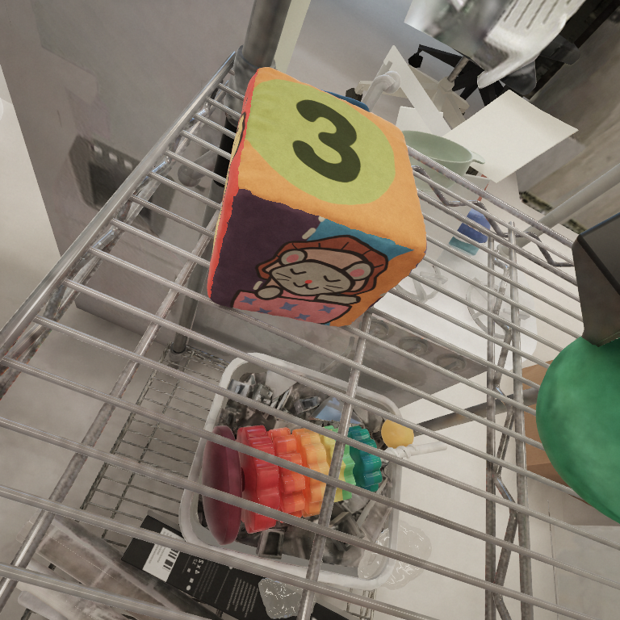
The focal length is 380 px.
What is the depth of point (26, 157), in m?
0.975
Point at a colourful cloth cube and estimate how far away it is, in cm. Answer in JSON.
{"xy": [291, 203], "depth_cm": 13.1}
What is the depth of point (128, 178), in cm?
20.2
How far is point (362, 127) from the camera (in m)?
0.167
